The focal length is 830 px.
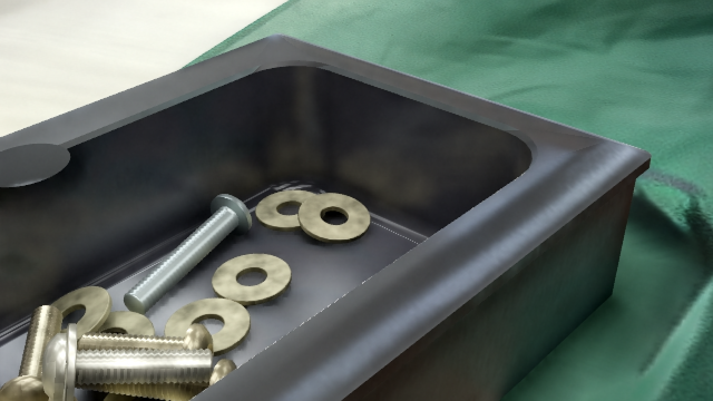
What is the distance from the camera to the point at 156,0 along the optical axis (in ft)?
1.23

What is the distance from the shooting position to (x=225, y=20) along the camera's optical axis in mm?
350

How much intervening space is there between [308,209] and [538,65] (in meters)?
0.11

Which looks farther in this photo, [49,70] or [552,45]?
[49,70]

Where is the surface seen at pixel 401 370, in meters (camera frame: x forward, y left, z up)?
(0.123, -0.007, -0.025)

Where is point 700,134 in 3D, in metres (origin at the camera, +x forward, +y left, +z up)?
(0.223, -0.093, 0.018)

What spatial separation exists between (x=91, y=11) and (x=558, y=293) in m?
0.28

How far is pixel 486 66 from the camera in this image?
0.28 m

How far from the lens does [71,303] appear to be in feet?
0.57

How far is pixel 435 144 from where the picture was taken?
7.22 inches

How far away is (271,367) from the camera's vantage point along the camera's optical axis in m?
0.11

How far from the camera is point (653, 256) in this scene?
192 millimetres

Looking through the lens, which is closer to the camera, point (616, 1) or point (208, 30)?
point (616, 1)

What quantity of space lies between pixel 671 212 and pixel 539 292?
0.07 m

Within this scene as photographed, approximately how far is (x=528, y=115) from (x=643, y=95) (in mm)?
99

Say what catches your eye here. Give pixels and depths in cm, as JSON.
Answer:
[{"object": "metal bolt", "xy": [96, 363], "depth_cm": 13.6}, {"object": "gold washer", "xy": [315, 230], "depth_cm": 19.4}, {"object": "silver bolt", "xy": [162, 281], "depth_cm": 17.7}]

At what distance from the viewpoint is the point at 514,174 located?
17.0 centimetres

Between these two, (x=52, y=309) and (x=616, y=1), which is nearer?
(x=52, y=309)
